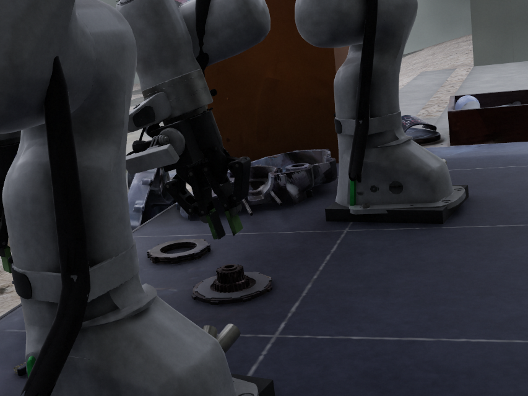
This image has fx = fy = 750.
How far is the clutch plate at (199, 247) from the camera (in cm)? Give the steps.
Physical span ≈ 9.9 cm
Opposite edges: (149, 254), (207, 243)
Span in pixels = sqrt((207 - 149)^2 + (254 - 243)^2) = 59 px
Distance from the camera = focal length * physical span / span in pixels = 750 * 9.9 / 59 = 125.8 cm
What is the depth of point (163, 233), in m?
1.391
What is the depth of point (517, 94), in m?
2.175
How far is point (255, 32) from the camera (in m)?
1.031
